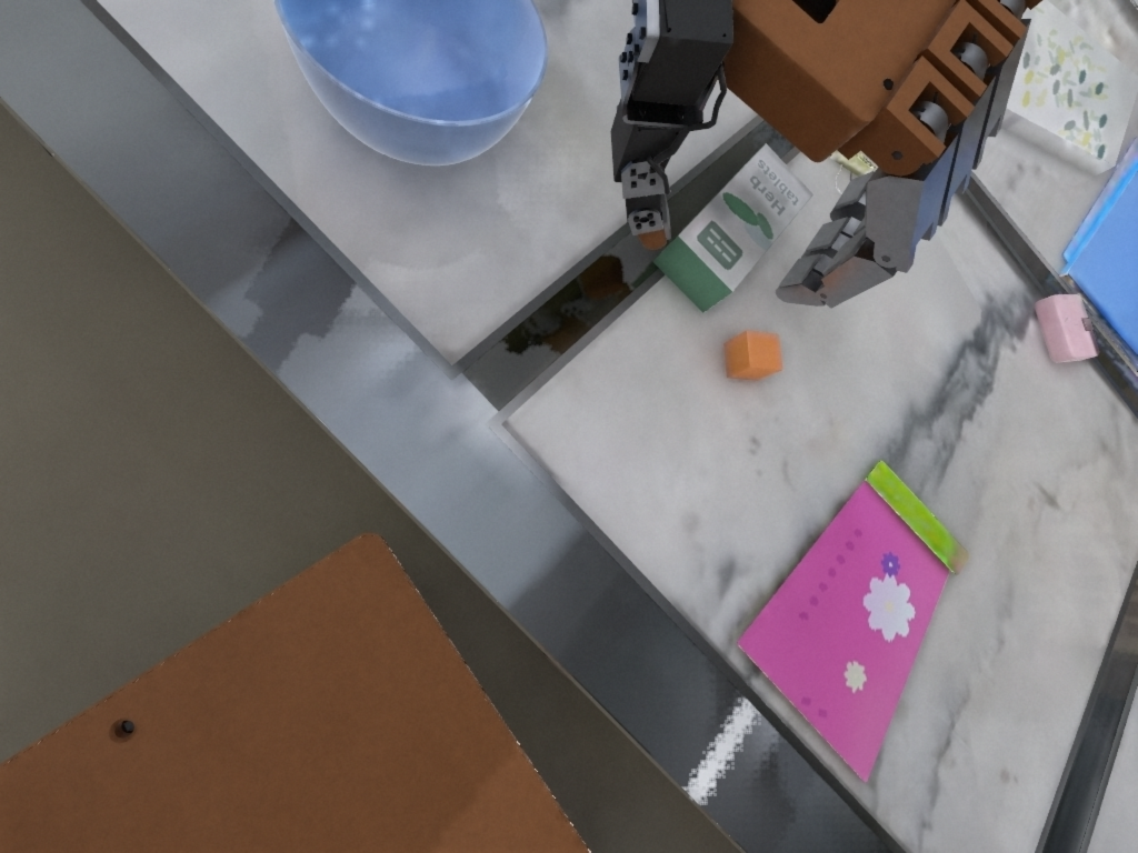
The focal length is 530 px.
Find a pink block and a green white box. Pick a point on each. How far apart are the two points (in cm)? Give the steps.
Pink block: pixel (1067, 339), depth ≈ 52.7 cm
Green white box: pixel (754, 229), depth ≈ 39.5 cm
Gap across the image ≈ 36.3 cm
Depth gap = 52.7 − 39.5 = 13.2 cm
Distance = √(gap across the image² + depth gap²) = √(36.3² + 13.2²) = 38.6 cm
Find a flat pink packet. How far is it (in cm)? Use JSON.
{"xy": [867, 590], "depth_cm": 40.5}
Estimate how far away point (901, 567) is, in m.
0.42
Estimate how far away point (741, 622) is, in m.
0.37
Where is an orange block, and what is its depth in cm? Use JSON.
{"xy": [744, 360], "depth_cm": 38.8}
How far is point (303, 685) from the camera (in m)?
0.32
